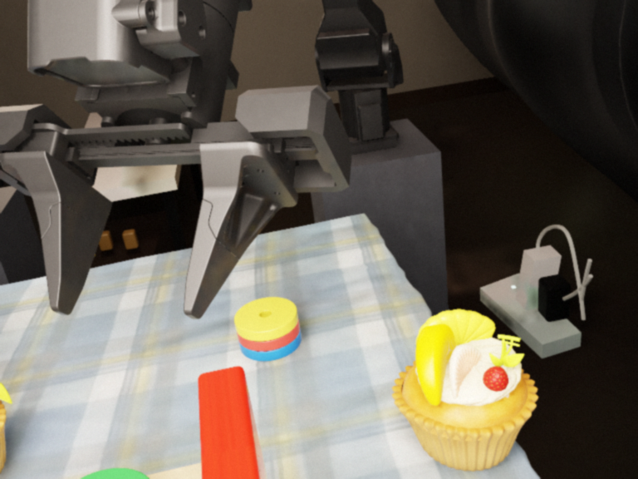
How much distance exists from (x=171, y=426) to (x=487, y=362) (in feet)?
0.63

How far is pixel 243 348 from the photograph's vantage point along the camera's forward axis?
0.46 metres

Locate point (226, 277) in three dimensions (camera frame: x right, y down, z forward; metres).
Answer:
(-0.043, 0.018, 0.316)

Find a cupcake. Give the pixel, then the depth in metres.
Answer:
(442, 402), 0.331 metres

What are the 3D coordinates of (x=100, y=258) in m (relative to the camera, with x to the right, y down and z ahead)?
(-0.589, 0.051, 1.841)

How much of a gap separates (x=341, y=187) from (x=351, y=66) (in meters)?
0.43

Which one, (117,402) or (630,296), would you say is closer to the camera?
(117,402)

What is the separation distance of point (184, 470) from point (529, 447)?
121.2 cm

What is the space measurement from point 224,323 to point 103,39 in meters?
0.27

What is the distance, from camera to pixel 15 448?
40.6 centimetres

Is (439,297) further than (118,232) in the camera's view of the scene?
No

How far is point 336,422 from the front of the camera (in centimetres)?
39.3

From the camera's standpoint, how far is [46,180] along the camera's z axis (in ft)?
1.06

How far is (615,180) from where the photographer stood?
1.48 m

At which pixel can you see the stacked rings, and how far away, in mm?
(260,324), 450 mm

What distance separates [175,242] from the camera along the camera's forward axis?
1.89 m

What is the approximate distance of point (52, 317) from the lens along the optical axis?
541mm

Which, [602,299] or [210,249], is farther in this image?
[602,299]

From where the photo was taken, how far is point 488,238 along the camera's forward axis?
215.2 cm
